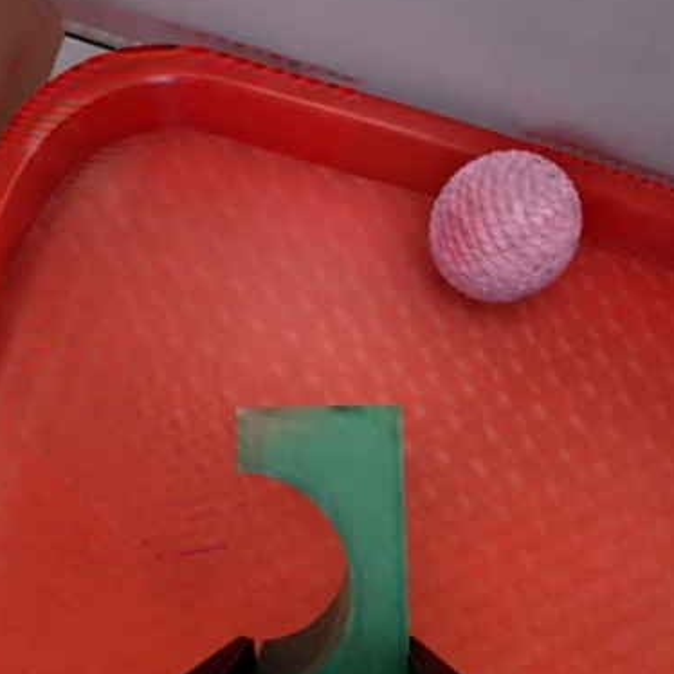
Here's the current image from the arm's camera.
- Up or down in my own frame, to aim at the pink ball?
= up
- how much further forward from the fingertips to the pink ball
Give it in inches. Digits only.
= 2.8
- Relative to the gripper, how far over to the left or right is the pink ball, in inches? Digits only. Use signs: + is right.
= 1.8
